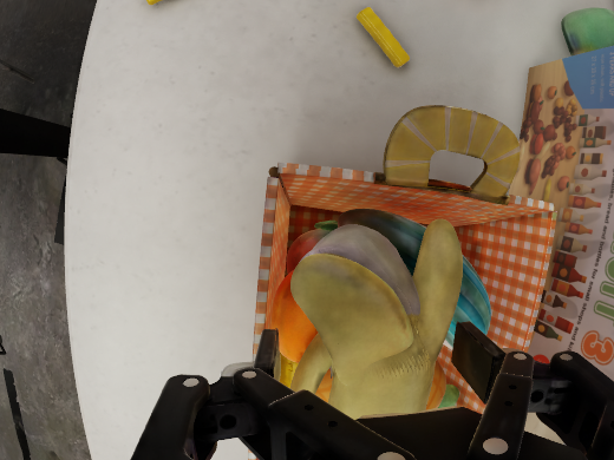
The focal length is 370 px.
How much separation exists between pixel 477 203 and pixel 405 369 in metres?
0.109

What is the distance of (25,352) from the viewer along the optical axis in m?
1.028

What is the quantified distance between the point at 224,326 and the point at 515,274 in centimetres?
21.4

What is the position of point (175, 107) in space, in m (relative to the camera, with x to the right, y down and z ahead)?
(-0.093, -0.087, 0.238)

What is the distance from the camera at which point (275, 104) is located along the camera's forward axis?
251 millimetres

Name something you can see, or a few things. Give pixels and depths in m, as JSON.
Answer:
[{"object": "yellow plush banana", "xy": [390, 311], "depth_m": 0.137}, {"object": "yellow toy fry", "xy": [373, 30], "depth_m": 0.246}]

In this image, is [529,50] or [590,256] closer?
[590,256]

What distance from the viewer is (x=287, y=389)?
100 mm

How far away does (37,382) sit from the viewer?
1050 millimetres

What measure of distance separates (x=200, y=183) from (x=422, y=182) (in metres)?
0.153

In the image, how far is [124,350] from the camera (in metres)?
0.254

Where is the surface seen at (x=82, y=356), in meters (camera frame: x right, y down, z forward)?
(-0.183, 0.102, 0.247)

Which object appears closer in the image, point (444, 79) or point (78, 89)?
point (78, 89)

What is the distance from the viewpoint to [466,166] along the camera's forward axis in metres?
0.288

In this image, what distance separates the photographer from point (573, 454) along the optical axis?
2.44 inches

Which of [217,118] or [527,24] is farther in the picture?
[527,24]

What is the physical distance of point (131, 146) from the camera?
0.773 feet

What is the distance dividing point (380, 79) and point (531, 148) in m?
0.149
